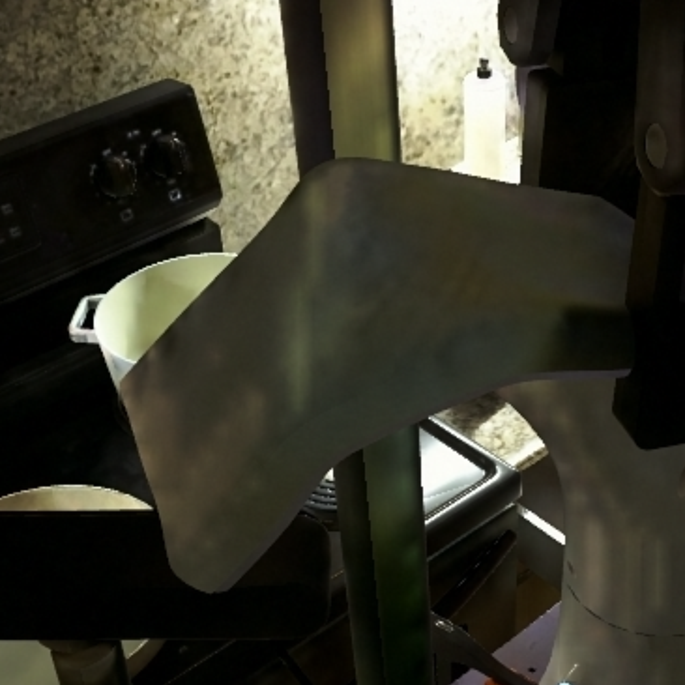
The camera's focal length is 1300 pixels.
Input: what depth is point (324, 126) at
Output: around 331 millimetres
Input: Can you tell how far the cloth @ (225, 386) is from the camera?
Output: around 185 millimetres
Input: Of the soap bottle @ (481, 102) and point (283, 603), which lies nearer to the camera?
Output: point (283, 603)
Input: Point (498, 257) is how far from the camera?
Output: around 171 millimetres
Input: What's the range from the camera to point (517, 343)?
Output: around 163 millimetres
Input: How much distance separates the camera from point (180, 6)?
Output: around 1700 millimetres
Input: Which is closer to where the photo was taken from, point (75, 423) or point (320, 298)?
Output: point (320, 298)
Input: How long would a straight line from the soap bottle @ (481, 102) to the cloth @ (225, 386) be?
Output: around 1870 millimetres
